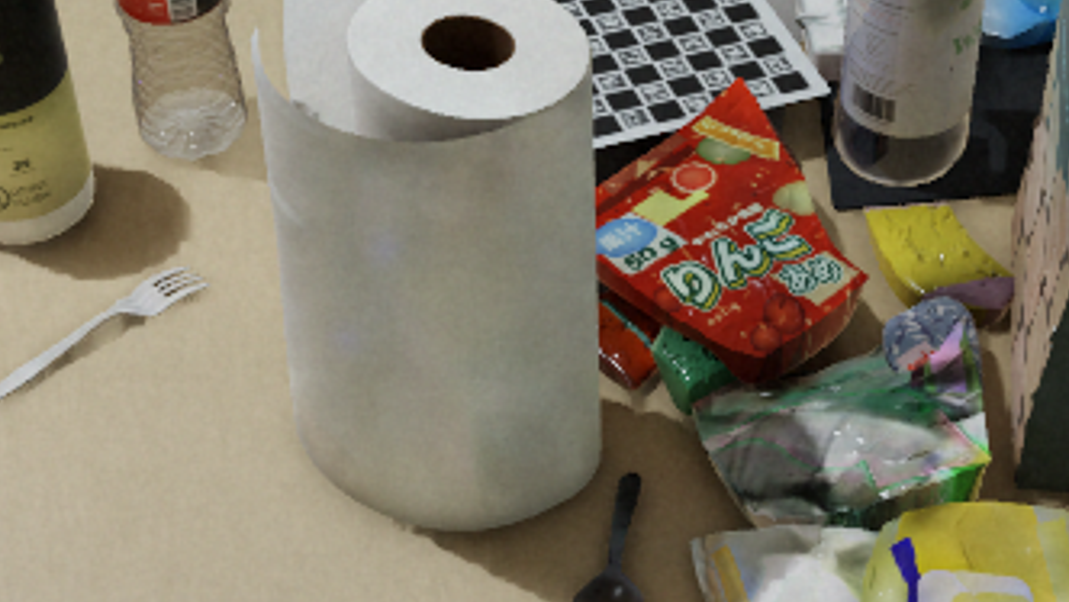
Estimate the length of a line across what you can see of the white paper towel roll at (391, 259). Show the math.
Actual size ≈ 16.2 cm
Opposite edges: (280, 272), (595, 236)
Size in pixels = √((595 - 280)² + (272 - 236)²) = 317 px
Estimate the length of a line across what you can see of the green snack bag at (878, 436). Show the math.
Actual size ≈ 14.3 cm
Opposite edges: (721, 478), (981, 410)
Size in pixels = √((981 - 721)² + (478 - 410)²) = 269 px
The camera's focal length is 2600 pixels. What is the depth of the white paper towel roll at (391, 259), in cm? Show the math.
Distance = focal length × actual size / size in pixels = 2600 × 16.2 / 317 = 132.9 cm
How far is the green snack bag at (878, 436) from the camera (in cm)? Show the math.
Distance = focal length × actual size / size in pixels = 2600 × 14.3 / 269 = 138.2 cm
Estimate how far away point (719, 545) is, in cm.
136.4
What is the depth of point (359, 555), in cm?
138.4
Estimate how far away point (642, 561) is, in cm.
137.8
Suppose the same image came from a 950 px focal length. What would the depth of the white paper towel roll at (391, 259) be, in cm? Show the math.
Distance = focal length × actual size / size in pixels = 950 × 16.2 / 317 = 48.5 cm
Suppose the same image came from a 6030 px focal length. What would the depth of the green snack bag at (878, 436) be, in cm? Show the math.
Distance = focal length × actual size / size in pixels = 6030 × 14.3 / 269 = 320.6 cm
